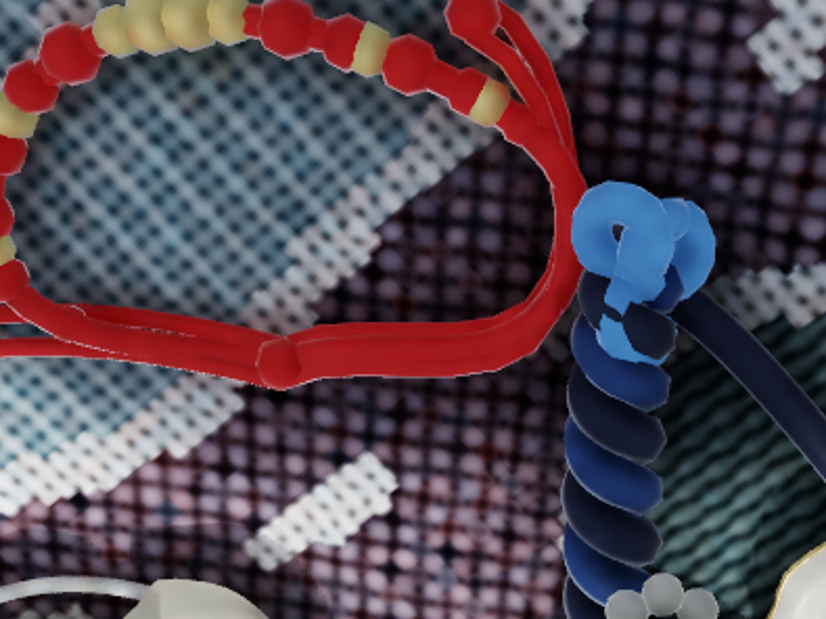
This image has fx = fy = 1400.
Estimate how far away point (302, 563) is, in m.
0.15
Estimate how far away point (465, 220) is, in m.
0.13
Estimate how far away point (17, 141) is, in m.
0.13
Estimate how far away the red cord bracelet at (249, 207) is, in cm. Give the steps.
Physical size ≈ 3.6 cm
Edge pixels: (248, 382), (251, 4)
Size in the image = √((251 - 248)² + (382 - 4)²) = 378 px
Distance from the camera = focal length · physical size / size in the image = 1400 · 3.6 / 378 = 13.3 cm
